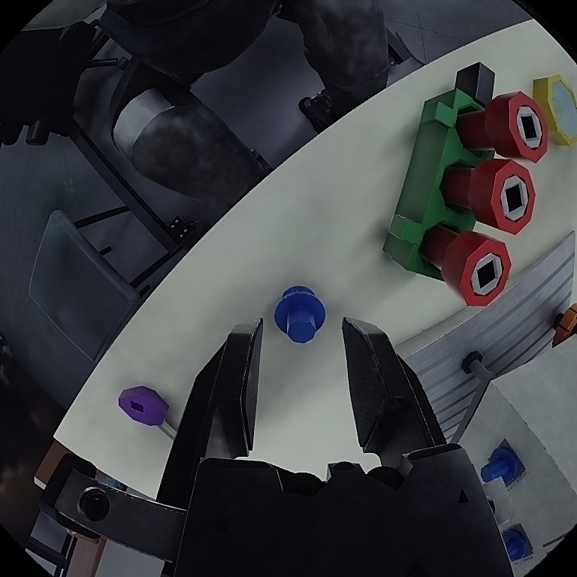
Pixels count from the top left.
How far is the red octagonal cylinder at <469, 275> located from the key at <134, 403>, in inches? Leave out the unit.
8.6
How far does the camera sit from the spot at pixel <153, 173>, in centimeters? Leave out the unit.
20.5
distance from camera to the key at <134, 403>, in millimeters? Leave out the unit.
160
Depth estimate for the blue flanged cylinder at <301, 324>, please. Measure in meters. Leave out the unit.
0.101
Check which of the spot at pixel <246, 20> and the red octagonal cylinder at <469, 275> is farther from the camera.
spot at pixel <246, 20>
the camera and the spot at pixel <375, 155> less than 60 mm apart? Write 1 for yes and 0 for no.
0
